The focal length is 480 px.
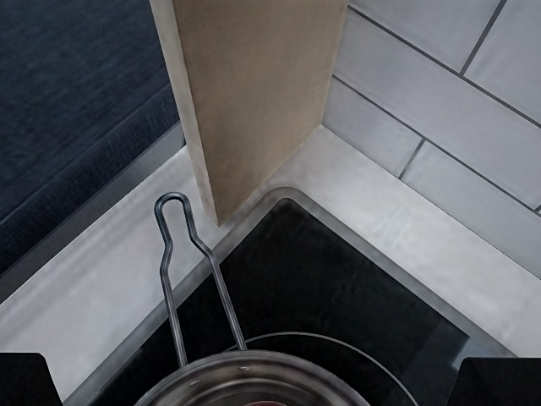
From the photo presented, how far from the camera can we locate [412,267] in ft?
0.683

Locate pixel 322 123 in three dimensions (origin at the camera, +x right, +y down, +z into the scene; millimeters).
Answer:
(26, -39, 237)

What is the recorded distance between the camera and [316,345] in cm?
18.9

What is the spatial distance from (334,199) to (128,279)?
9.7 cm

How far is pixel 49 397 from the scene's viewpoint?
0.172ft

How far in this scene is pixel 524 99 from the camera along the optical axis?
14.9 cm

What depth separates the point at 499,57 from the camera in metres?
0.145

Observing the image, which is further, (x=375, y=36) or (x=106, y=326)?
(x=106, y=326)

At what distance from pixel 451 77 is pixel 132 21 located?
18.5 cm

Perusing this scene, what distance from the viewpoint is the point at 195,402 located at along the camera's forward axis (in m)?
0.178

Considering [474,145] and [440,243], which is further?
[440,243]

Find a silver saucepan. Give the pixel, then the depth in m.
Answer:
[252, 373], 0.180 m

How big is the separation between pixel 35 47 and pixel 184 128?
125 mm

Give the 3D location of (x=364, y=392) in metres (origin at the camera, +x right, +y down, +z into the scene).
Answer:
(0.036, 0.071, 0.182)

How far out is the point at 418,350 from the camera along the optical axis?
18.9 cm

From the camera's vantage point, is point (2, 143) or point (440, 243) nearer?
point (440, 243)

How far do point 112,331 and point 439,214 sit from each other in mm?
150

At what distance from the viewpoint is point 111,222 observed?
0.213 m
